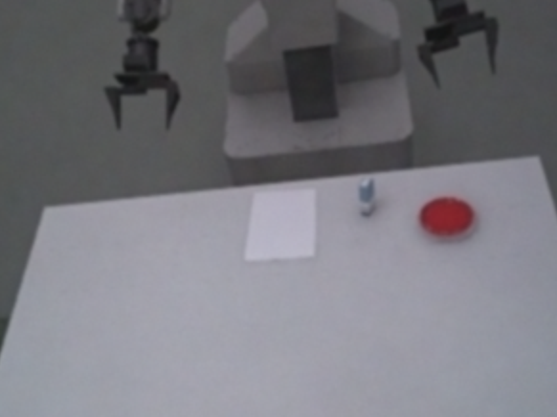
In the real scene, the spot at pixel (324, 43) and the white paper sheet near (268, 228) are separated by 0.89 m, point to point.
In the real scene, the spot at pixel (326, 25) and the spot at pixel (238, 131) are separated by 0.39 m, point to point.
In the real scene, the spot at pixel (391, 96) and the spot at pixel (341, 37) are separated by 0.21 m, point to point.
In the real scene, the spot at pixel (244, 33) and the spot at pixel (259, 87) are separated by 0.15 m, point to point.
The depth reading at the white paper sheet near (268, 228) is 1.19 m.
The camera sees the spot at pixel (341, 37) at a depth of 2.15 m.
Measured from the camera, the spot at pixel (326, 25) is 1.92 m away.
